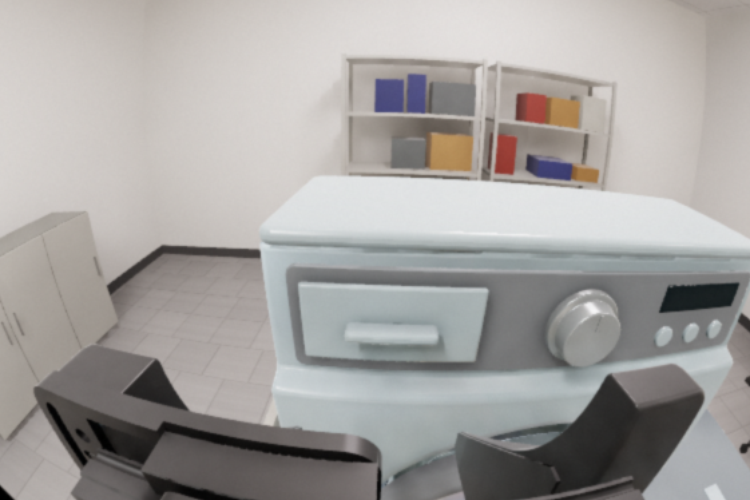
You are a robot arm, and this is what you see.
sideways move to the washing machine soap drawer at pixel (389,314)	4 millimetres to the right
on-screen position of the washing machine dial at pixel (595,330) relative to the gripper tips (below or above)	Above
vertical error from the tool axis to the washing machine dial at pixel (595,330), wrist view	30 millimetres up
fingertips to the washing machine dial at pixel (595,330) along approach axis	39 millimetres
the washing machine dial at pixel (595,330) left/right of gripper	Right
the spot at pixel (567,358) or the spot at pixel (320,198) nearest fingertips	The spot at pixel (567,358)
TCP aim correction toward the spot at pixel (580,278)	112 millimetres to the right / 55 millimetres up
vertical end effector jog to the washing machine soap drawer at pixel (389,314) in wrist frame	35 millimetres up
